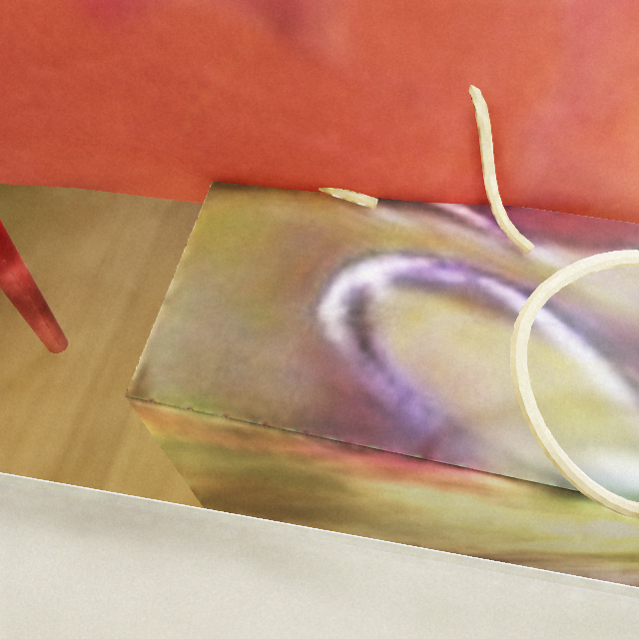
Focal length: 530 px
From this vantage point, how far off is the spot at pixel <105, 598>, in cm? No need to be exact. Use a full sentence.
Seen from the camera, the spot at pixel <105, 598> lies at a depth of 8 centimeters.
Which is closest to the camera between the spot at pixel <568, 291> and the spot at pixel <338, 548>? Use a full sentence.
Comparing the spot at pixel <568, 291> with the spot at pixel <338, 548>, the nearer to the camera is the spot at pixel <338, 548>.
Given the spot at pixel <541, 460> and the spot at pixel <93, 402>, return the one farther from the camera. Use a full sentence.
Between the spot at pixel <541, 460> and the spot at pixel <93, 402>, the more distant from the lens is the spot at pixel <93, 402>.
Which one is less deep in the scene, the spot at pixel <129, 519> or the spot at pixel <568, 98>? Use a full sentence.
In the depth comparison of the spot at pixel <129, 519> and the spot at pixel <568, 98>, the closer one is the spot at pixel <129, 519>.
